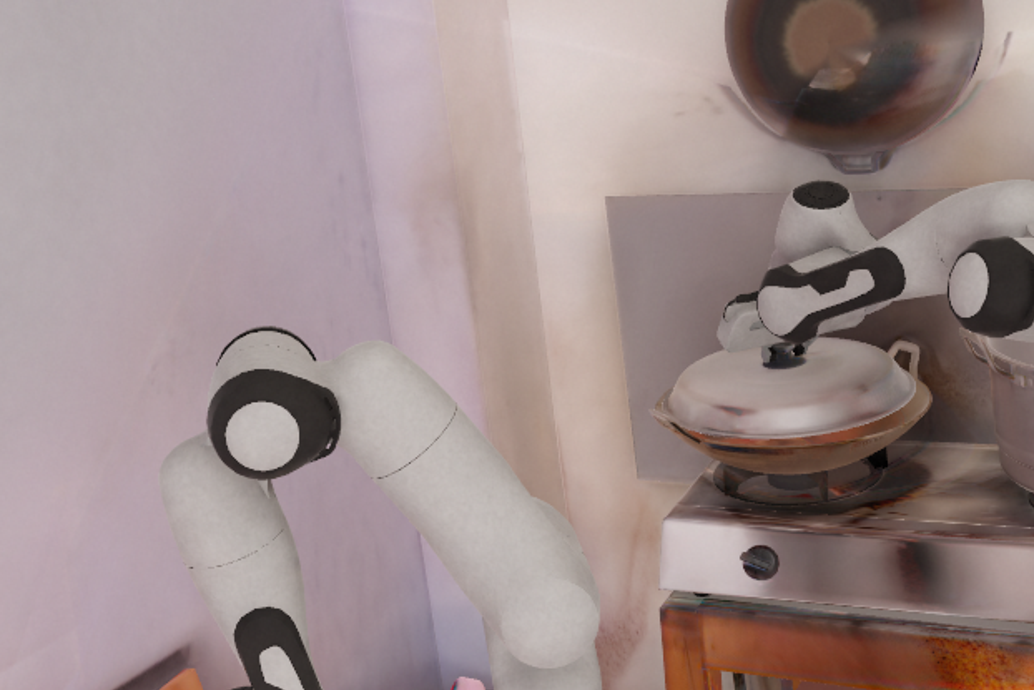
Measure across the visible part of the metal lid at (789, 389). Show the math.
True span: about 33.9 cm
Endpoints: (661, 402), (912, 377)
Span in the image = sqrt((912 - 661)^2 + (402 - 377)^2) = 252 px
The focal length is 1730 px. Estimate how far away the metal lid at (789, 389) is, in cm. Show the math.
Depth = focal length * true span / span in the image = 1730 * 33.9 / 252 = 232.7 cm
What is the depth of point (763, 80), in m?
2.358
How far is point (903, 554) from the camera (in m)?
2.208
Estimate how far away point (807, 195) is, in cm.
218.3
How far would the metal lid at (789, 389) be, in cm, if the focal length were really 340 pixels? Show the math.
Depth = focal length * true span / span in the image = 340 * 33.9 / 252 = 45.7 cm
